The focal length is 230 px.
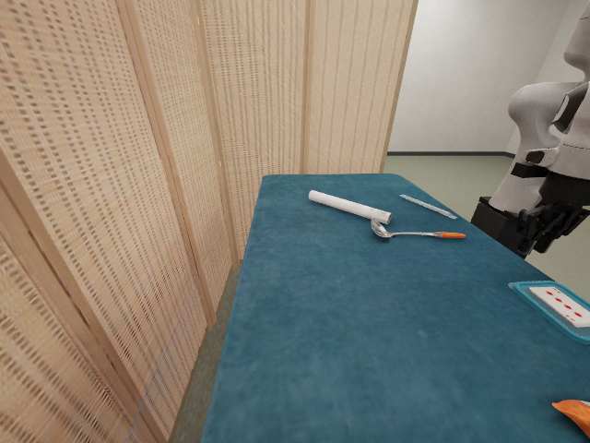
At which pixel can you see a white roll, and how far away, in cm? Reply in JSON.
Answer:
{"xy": [369, 211], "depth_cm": 75.4}

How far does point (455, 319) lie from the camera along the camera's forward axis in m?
0.430

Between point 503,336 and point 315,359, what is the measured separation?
0.332m

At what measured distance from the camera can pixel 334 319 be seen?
0.428 metres

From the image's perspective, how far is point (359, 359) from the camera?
1.195 feet

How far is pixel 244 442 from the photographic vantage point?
27.7 cm

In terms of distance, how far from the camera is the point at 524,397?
1.051ft

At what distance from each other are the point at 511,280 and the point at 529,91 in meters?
0.584

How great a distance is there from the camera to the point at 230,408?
0.306 meters

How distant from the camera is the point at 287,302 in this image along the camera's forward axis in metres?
0.463

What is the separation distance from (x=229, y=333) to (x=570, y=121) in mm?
710

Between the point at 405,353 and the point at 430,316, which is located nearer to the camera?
the point at 405,353

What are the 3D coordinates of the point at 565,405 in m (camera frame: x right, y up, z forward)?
(0.345, -0.235, 0.296)

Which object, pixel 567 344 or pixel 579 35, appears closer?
pixel 567 344

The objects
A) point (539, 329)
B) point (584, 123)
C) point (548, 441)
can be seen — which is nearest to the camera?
point (548, 441)

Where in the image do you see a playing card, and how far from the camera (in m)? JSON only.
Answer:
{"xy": [552, 294], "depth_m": 0.470}

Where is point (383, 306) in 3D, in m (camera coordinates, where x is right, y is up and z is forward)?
(0.175, -0.167, 0.455)

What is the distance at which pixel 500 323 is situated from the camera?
0.424 m

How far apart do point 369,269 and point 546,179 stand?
0.374m

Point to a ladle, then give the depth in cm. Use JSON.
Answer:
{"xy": [380, 233], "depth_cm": 64.5}
